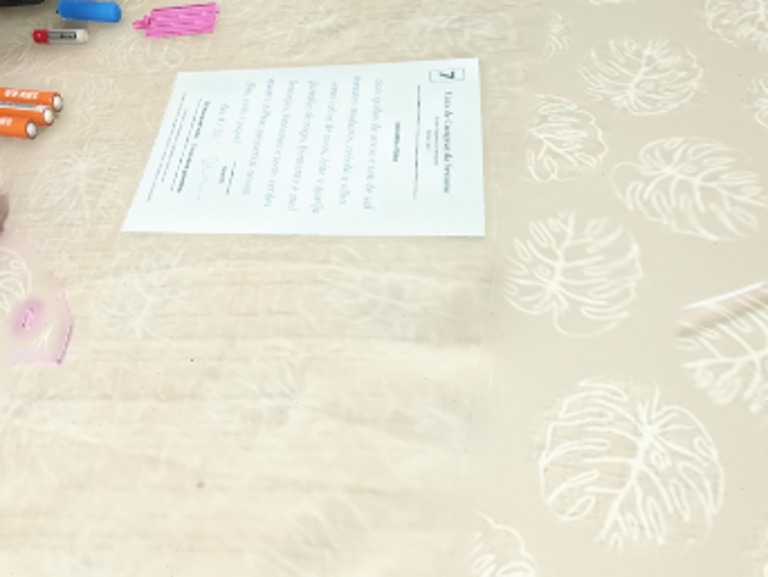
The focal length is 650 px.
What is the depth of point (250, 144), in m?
0.422
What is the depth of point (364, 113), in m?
0.426
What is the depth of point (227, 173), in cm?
41.0
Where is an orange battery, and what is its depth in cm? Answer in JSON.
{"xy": [43, 117], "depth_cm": 44.8}
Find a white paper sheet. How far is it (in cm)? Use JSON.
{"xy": [382, 162], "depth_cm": 40.0}
